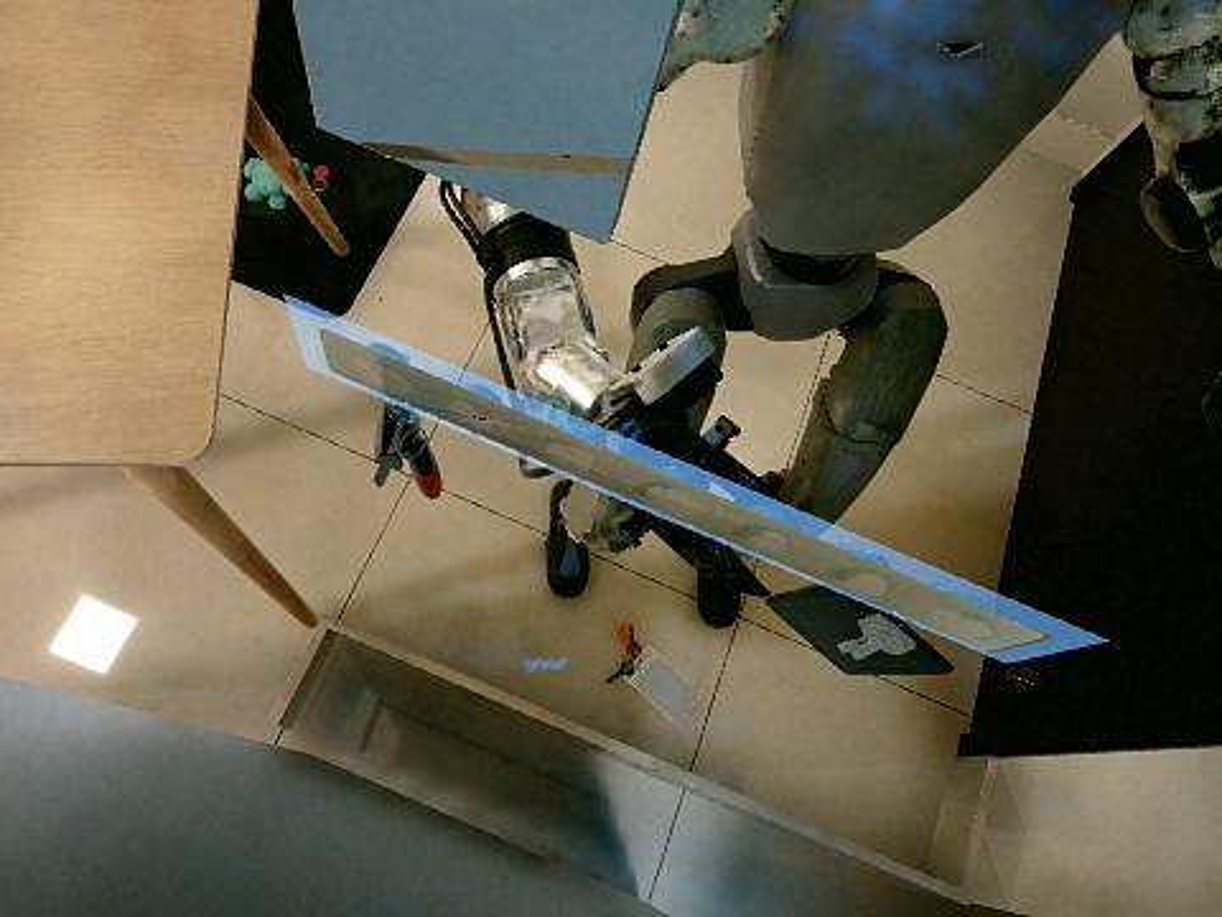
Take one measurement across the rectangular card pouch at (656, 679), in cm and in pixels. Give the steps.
Real size ≈ 11.2 cm
Edges: (636, 661), (689, 709)
Apparent size = √((689 − 636)² + (709 − 661)²) = 72 px
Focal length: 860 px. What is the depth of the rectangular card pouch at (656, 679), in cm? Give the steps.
Distance = focal length × real size ÷ apparent size = 860 × 11.2 ÷ 72 = 133.8 cm
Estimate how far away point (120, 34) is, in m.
0.788
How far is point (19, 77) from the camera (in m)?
0.759
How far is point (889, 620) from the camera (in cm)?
42.5
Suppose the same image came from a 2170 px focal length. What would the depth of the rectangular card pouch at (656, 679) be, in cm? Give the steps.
Distance = focal length × real size ÷ apparent size = 2170 × 11.2 ÷ 72 = 337.6 cm
